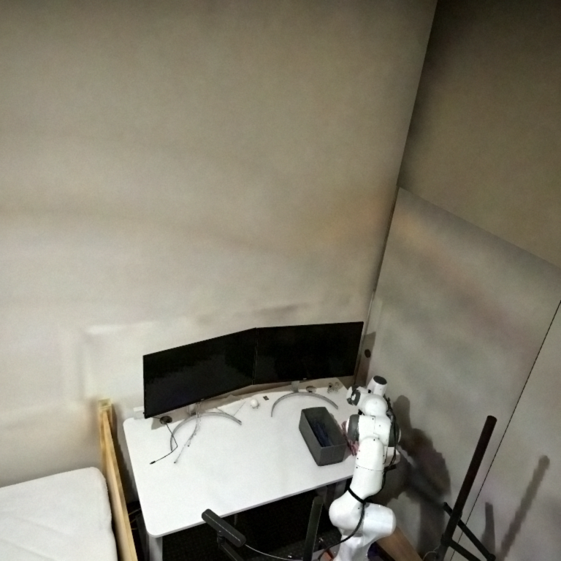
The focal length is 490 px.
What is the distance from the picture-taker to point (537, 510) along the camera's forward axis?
83.30 inches

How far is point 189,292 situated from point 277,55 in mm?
1177

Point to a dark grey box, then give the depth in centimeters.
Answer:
(306,431), 262.0 centimeters

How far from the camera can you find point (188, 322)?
2556 millimetres

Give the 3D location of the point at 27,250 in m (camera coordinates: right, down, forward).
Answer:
(-1.057, -0.127, 2.051)

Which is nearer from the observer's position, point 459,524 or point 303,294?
point 459,524

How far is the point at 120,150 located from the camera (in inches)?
79.66

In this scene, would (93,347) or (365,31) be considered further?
(93,347)

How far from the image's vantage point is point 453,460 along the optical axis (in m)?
2.554

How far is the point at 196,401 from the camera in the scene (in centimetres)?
254.8

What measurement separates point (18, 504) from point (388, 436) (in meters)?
1.759

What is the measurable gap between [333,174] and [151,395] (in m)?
1.421

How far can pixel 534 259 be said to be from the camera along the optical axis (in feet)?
6.583

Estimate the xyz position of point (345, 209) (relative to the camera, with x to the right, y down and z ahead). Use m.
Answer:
(0.353, -0.384, 2.649)

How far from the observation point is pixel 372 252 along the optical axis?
2874 mm

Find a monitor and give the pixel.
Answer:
(285, 364)

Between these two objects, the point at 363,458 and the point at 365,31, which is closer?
the point at 363,458

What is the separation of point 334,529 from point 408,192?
212.4cm

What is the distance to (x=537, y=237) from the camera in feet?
6.447
